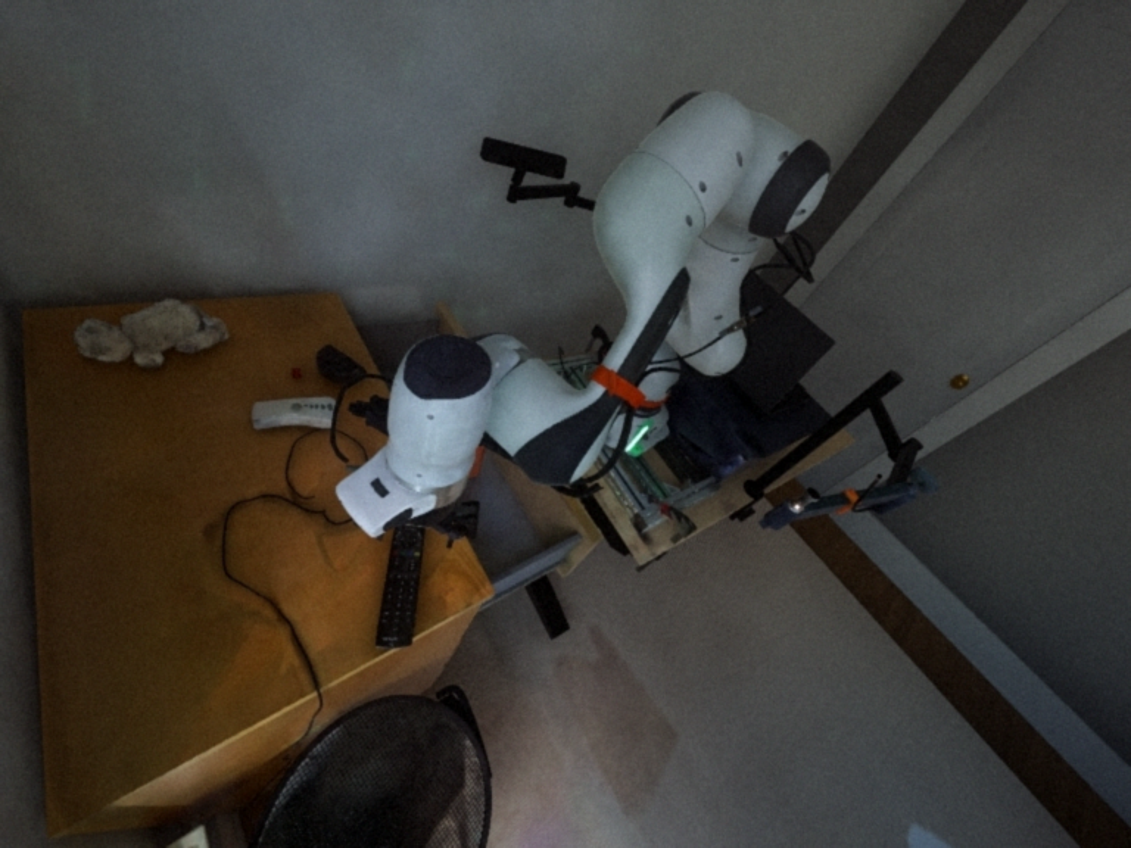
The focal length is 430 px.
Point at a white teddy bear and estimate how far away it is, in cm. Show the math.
Pixel: (175, 320)
Edges: (144, 307), (158, 366)
Span in pixels = √((158 - 144)² + (366 - 307)²) = 61 px
Real span ≈ 9.9 cm
Depth = focal length · real span / span in pixels = 430 · 9.9 / 61 = 69.8 cm
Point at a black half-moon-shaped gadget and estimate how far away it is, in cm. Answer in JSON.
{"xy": [329, 364], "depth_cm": 83.2}
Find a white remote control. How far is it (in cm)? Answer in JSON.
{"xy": [312, 407], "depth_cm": 76.7}
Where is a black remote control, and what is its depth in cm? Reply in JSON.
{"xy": [398, 613], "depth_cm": 61.0}
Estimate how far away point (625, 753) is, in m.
1.287
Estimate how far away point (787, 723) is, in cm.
151.8
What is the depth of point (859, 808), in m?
1.418
